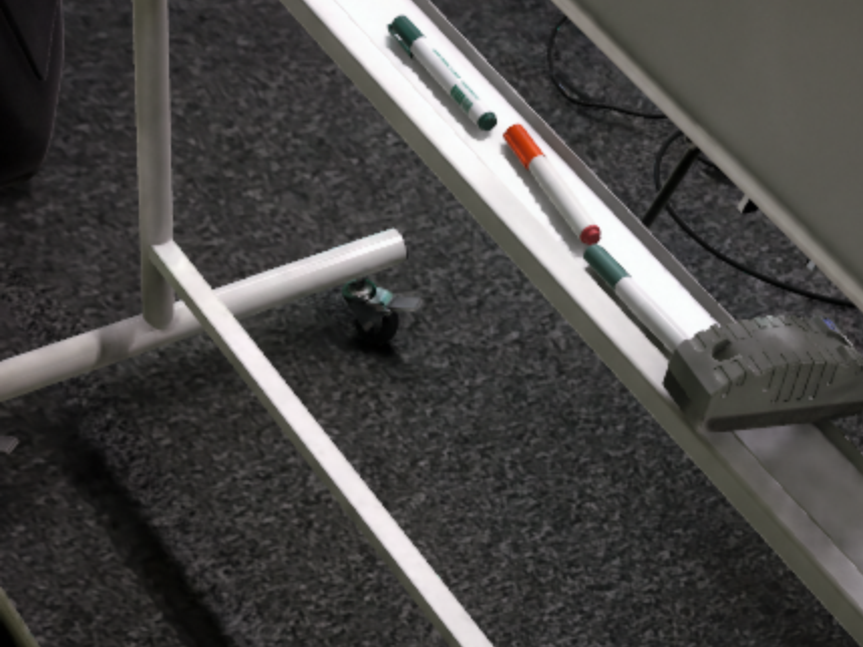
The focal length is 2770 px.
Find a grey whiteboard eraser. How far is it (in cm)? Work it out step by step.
Location: (731, 394)
Opposite edges: (762, 317), (774, 425)
Apparent size = sqrt((774 - 762)^2 + (425 - 317)^2) = 109 px
True size: about 7.4 cm
Distance = focal length * true size / apparent size = 2770 * 7.4 / 109 = 188.1 cm
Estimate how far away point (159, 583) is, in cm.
262.4
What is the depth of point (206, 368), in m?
2.847
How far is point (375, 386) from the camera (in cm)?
285.1
